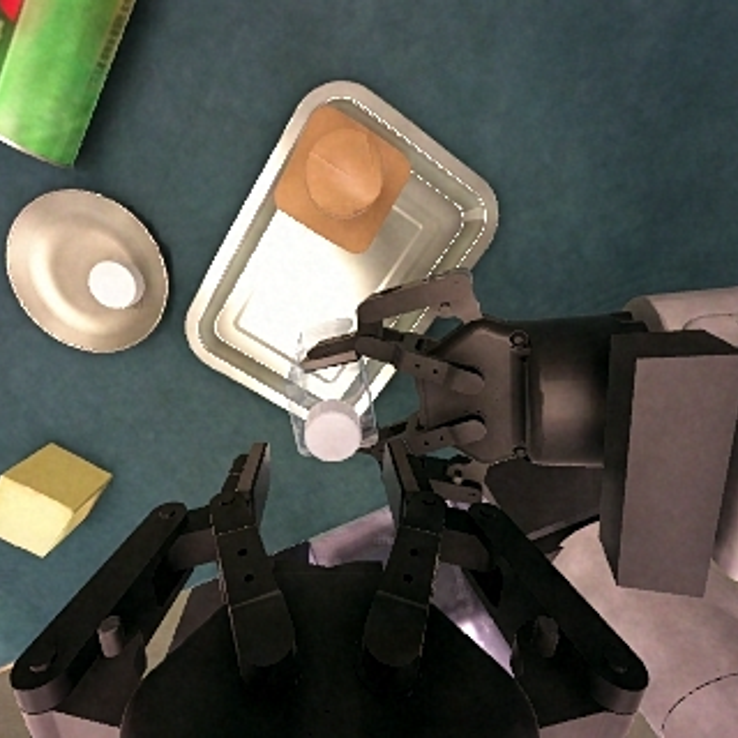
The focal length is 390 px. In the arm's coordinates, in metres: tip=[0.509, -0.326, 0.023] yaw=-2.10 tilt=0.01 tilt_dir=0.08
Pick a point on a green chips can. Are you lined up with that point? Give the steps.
Green chips can: pixel (14, 61)
Spot straight below the gripper: (327, 441)
Error right in the image: about -0.189 m
Error up in the image: about 0.196 m
Image right, in the arm's axes = (cos(yaw), sin(yaw)) = (cos(-2.10), sin(-2.10)) = (-0.505, -0.863)
Image up, in the arm's axes = (-sin(yaw), cos(yaw)) = (0.863, -0.505)
Move = error right * image right + error up * image up = -0.189 * (-0.505, -0.863) + 0.196 * (0.863, -0.505) = (0.265, 0.064) m
Target = tip + move = (0.509, -0.326) + (0.265, 0.064) = (0.774, -0.262) m
Length of the move = sqrt(0.265^2 + 0.064^2) = 0.273 m
Lined up (within 0.02 m)? 0.273 >= 0.02, so no
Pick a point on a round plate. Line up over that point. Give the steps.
Round plate: pixel (47, 294)
Spot straight below the gripper: (327, 441)
Error right in the image: about -0.245 m
Error up in the image: about 0.049 m
Image right, in the arm's axes = (cos(yaw), sin(yaw)) = (cos(-2.10), sin(-2.10)) = (-0.505, -0.863)
Image up, in the arm's axes = (-sin(yaw), cos(yaw)) = (0.863, -0.505)
Move = error right * image right + error up * image up = -0.245 * (-0.505, -0.863) + 0.049 * (0.863, -0.505) = (0.166, 0.187) m
Target = tip + move = (0.509, -0.326) + (0.166, 0.187) = (0.675, -0.139) m
Length of the move = sqrt(0.166^2 + 0.187^2) = 0.250 m
Lined up before moving (within 0.02 m)? 0.250 >= 0.02, so no
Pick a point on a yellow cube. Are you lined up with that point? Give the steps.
Yellow cube: pixel (63, 487)
Spot straight below the gripper: (327, 441)
Error right in the image: about -0.243 m
Error up in the image: about -0.124 m
Image right, in the arm's axes = (cos(yaw), sin(yaw)) = (cos(-2.10), sin(-2.10)) = (-0.505, -0.863)
Image up, in the arm's axes = (-sin(yaw), cos(yaw)) = (0.863, -0.505)
Move = error right * image right + error up * image up = -0.243 * (-0.505, -0.863) + (-0.124) * (0.863, -0.505) = (0.016, 0.272) m
Target = tip + move = (0.509, -0.326) + (0.016, 0.272) = (0.525, -0.054) m
Length of the move = sqrt(0.016^2 + 0.272^2) = 0.272 m
Lined up (within 0.02 m)? 0.272 >= 0.02, so no
